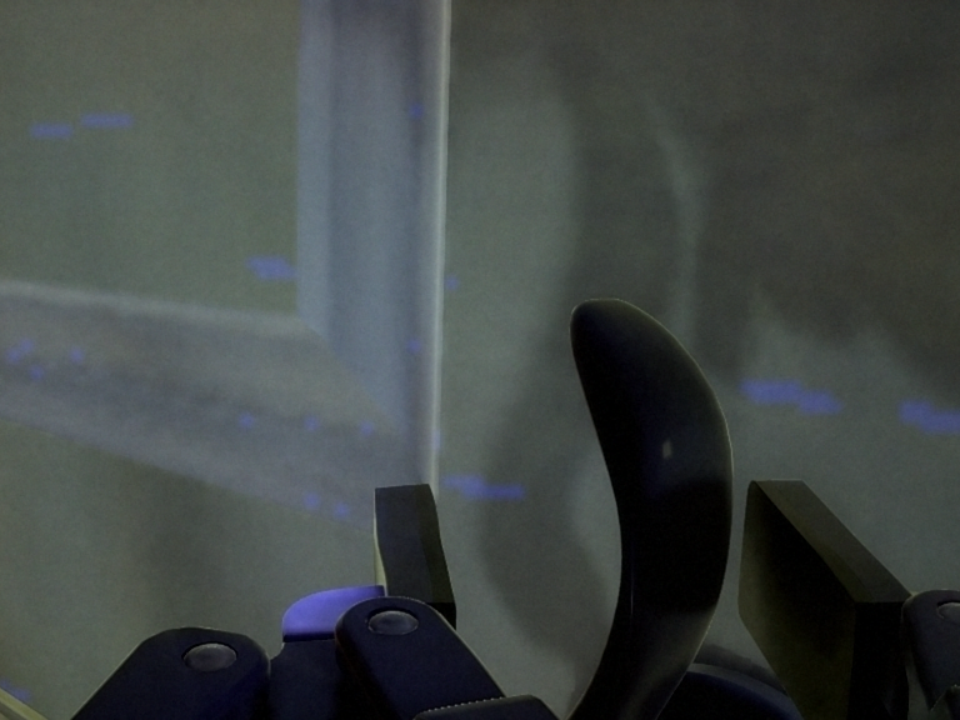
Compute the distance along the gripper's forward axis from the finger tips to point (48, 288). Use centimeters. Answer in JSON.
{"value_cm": 21.7}
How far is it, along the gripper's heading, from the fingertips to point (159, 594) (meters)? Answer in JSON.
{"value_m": 0.157}
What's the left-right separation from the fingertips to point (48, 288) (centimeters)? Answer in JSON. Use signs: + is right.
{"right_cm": -12.8}
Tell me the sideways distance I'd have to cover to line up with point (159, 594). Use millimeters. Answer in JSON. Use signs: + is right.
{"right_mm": -86}
